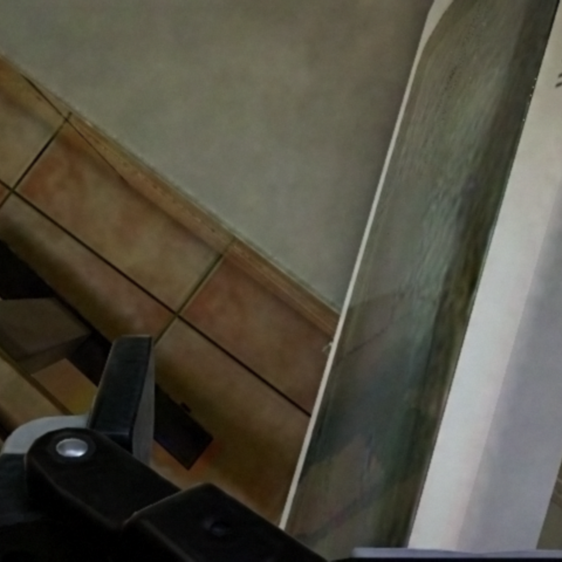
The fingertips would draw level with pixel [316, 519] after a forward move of 0.16 m.
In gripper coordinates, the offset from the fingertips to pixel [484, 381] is 0.05 m to the right, 0.03 m down and 0.06 m forward.
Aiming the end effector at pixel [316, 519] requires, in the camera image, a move down.
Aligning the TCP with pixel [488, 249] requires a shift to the right.
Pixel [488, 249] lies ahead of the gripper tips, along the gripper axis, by 0.09 m.
